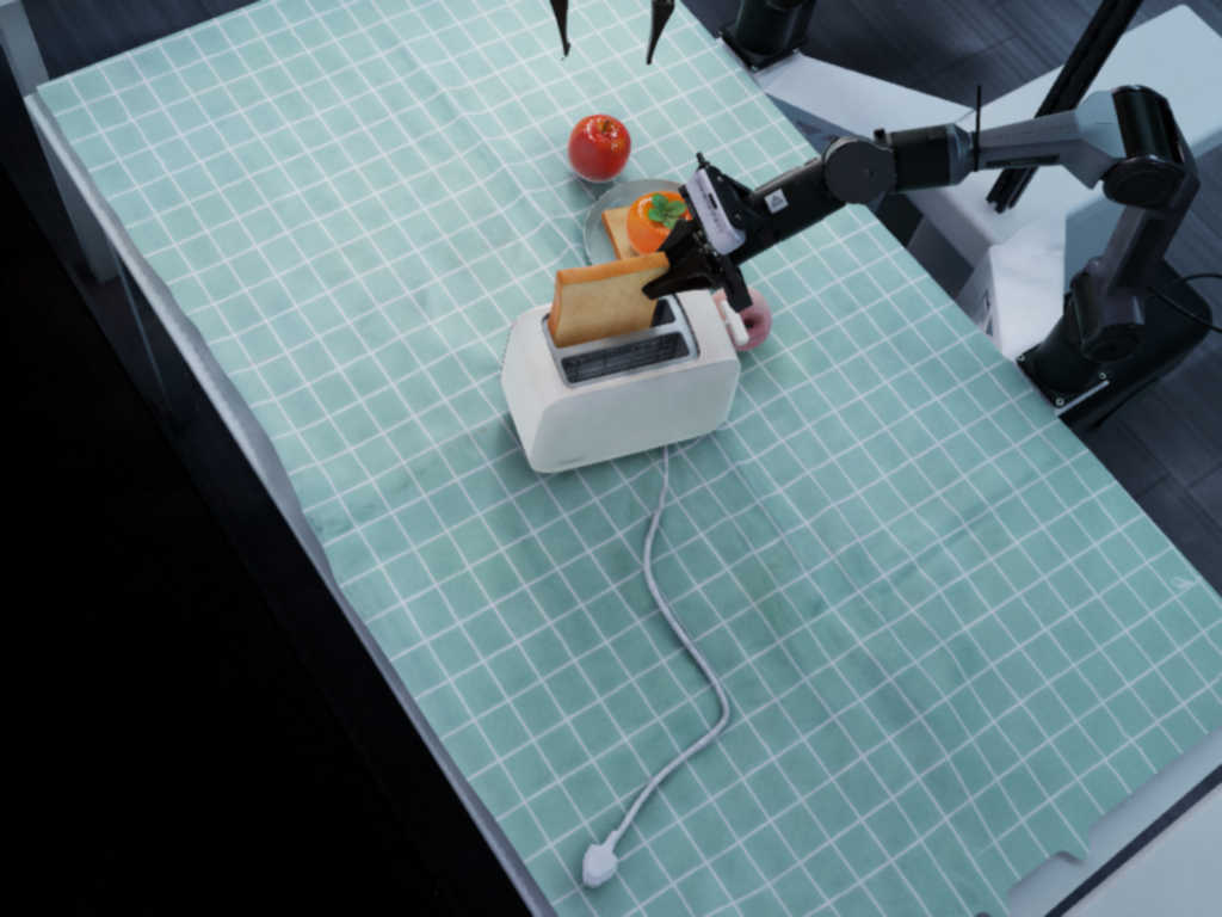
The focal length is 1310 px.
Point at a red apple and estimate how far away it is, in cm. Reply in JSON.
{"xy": [600, 136], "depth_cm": 154.9}
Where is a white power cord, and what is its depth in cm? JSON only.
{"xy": [596, 865], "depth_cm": 119.8}
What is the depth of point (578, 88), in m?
1.671
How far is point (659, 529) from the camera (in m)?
1.394
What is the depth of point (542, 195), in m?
1.579
